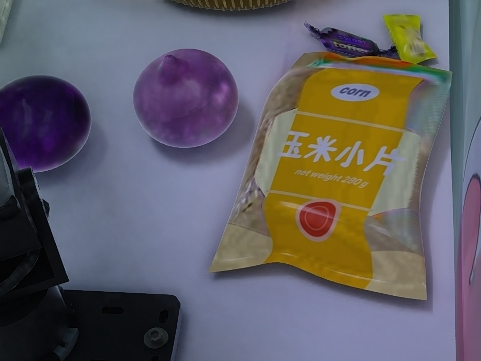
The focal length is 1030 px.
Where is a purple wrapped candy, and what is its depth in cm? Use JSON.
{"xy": [345, 44], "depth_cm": 84.6}
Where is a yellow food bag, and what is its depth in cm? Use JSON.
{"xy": [337, 216], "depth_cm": 70.0}
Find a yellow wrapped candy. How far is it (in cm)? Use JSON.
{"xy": [407, 38], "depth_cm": 84.4}
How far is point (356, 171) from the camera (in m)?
0.724
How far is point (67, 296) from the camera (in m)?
0.695
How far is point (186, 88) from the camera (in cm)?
74.7
